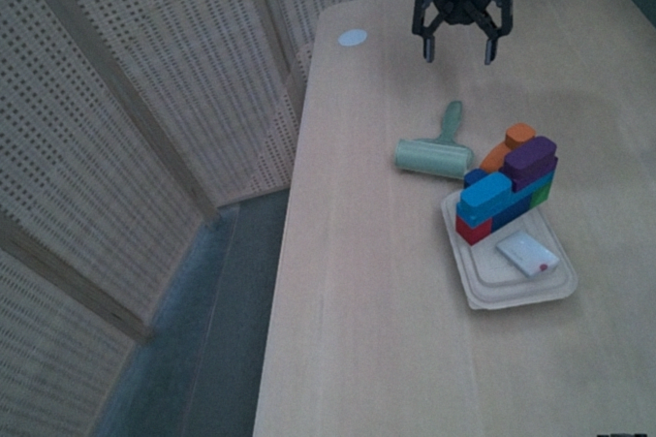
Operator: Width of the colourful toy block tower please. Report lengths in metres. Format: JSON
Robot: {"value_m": 0.089}
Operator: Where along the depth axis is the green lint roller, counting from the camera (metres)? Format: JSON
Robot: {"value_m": 0.668}
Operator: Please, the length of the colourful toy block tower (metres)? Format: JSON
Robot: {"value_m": 0.156}
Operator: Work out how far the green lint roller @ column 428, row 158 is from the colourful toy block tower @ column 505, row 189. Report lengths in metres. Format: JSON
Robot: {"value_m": 0.190}
